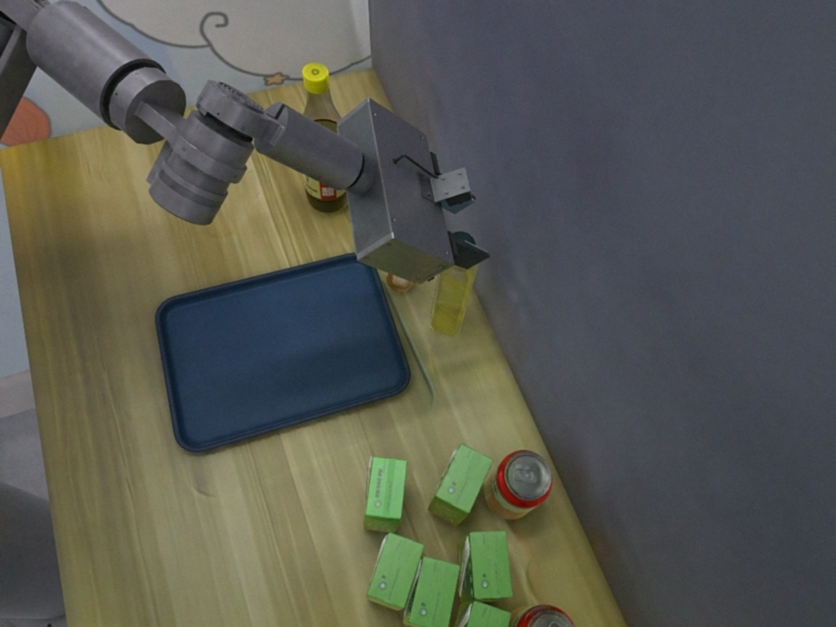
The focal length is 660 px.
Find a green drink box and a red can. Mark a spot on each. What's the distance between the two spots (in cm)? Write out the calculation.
Green drink box: at (380, 506), depth ~ 68.6 cm
Red can: at (516, 486), depth ~ 69.9 cm
Difference across the image ~ 14.3 cm
Depth difference = 69.9 - 68.6 = 1.3 cm
Total distance = sqrt(difference across the image**2 + depth difference**2) = sqrt(14.3**2 + 1.3**2) = 14.4 cm
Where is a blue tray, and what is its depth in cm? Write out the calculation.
Location: (321, 323)
Edges: (164, 380), (392, 315)
Apparent span = sqrt((392 - 164)**2 + (380 - 315)**2) = 237 px
Physical span ~ 29.9 cm
Depth = focal length * physical span / apparent span = 660 * 29.9 / 237 = 83.3 cm
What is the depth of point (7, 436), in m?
1.116
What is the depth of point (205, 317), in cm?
87.4
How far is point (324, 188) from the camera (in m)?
0.901
